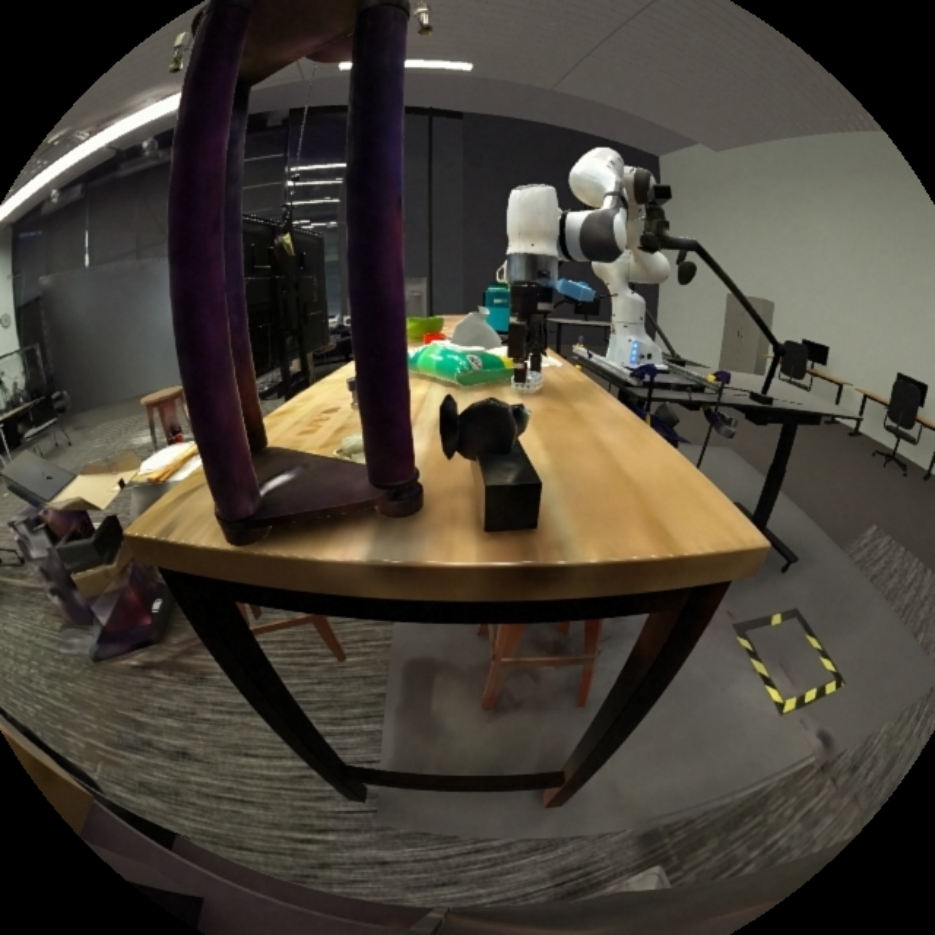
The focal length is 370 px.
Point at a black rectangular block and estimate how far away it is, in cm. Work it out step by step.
Pixel: (488, 440)
Opposite edges: (482, 400), (501, 531)
Apparent span = sqrt((501 - 482)^2 + (531 - 400)^2) = 132 px
True span ≈ 10.3 cm
Distance from the camera = focal length * true span / apparent span = 370 * 10.3 / 132 = 28.9 cm
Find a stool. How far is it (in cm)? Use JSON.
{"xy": [500, 646], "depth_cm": 89.5}
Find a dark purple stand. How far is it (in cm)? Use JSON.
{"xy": [240, 479], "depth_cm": 22.9}
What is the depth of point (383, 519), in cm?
28.8
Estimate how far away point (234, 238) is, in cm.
25.2
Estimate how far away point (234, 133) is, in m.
0.20
